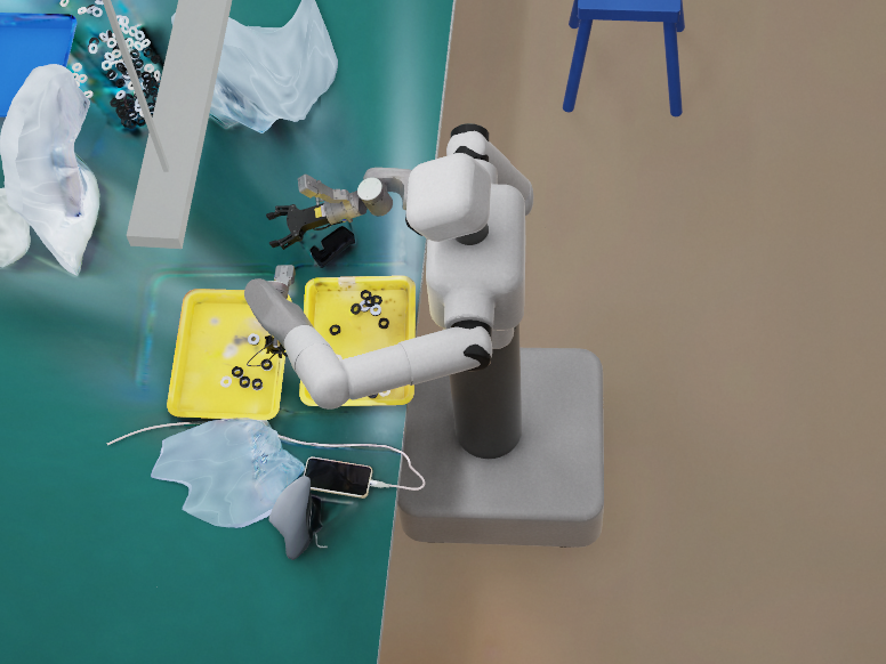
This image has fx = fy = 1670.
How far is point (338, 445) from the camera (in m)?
3.743
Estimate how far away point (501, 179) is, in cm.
364.7
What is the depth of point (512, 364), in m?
3.814
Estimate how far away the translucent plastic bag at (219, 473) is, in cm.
371.0
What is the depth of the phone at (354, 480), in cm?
370.9
